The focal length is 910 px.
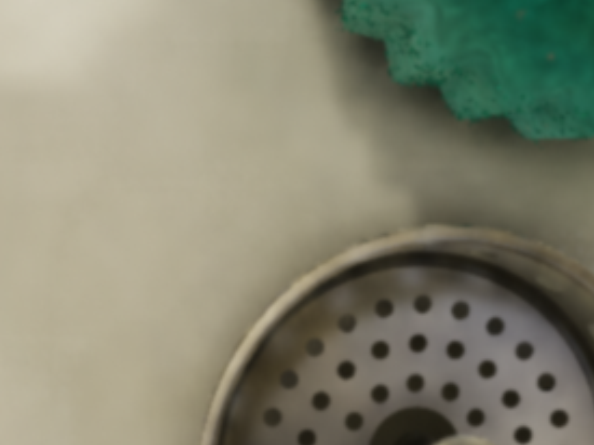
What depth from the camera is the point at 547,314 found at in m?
0.166

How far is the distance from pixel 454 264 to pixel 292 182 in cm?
3.4

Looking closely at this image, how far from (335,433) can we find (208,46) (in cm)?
7.4

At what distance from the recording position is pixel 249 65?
0.555 feet

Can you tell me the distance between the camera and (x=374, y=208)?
0.173 m

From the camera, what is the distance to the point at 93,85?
0.168 metres

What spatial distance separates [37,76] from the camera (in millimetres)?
167

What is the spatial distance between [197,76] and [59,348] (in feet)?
0.189

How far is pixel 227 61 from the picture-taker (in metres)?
0.169

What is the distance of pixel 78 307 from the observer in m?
0.171

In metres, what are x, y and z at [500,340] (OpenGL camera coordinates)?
(0.037, -0.021, -0.166)

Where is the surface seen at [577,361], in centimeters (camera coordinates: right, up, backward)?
(5.1, -2.5, -16.7)

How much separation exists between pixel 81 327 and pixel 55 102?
4.2 cm

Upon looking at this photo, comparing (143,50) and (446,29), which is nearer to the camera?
(446,29)

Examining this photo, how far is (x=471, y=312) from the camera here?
0.164 metres

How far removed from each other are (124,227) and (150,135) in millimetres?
18

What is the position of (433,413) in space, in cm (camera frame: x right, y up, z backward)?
(2.4, -3.4, -16.4)

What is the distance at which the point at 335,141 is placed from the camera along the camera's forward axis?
0.562ft

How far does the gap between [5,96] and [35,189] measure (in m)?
0.018
